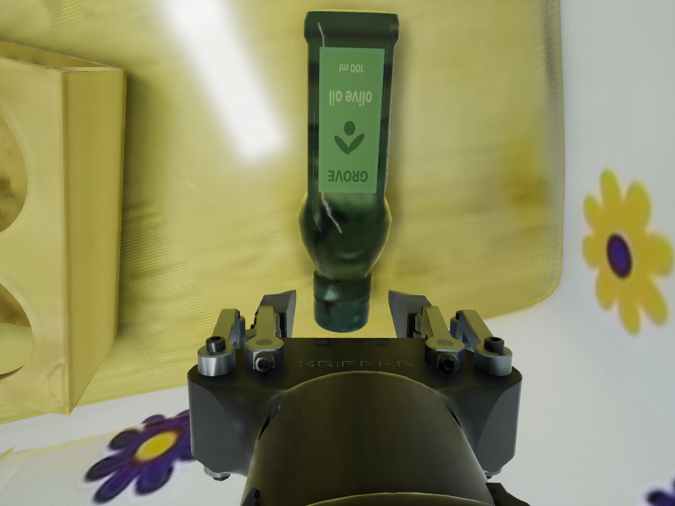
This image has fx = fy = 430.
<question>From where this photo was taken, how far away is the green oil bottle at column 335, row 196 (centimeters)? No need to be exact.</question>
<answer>About 20 centimeters</answer>
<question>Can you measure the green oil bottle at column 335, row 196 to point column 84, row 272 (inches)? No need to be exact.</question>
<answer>About 5 inches</answer>
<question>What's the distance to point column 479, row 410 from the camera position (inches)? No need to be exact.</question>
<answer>About 4 inches</answer>
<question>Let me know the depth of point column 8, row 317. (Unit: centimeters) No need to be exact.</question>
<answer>About 26 centimeters</answer>
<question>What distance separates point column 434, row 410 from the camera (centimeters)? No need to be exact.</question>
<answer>About 9 centimeters</answer>
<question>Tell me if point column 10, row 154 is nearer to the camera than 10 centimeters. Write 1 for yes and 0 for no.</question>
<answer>0</answer>
